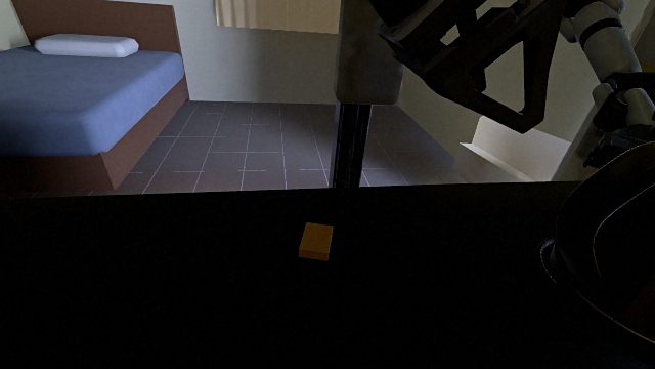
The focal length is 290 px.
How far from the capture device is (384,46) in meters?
0.701

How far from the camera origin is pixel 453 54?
0.472 feet

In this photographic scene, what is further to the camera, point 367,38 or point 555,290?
point 367,38

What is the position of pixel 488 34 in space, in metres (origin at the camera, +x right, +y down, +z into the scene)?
(0.076, -0.071, 0.139)

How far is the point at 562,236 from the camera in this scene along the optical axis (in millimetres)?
261

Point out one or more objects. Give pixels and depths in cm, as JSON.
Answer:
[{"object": "small flat rectangular block", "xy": [318, 237], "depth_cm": 35.2}]

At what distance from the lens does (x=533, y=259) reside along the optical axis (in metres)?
0.354

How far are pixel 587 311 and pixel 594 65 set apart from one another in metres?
0.507

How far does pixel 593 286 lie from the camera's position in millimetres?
276

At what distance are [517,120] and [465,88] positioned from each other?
0.169ft

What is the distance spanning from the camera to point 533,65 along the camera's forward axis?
0.158m

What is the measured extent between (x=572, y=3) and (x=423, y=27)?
727 mm

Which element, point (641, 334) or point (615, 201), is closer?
point (615, 201)

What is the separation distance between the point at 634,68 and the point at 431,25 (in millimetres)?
601

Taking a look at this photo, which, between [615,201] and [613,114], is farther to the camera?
[613,114]

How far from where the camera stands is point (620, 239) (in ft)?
0.847

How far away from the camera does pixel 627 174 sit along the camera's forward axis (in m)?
0.218

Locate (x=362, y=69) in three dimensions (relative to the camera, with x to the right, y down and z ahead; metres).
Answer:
(0.087, -0.283, 0.725)
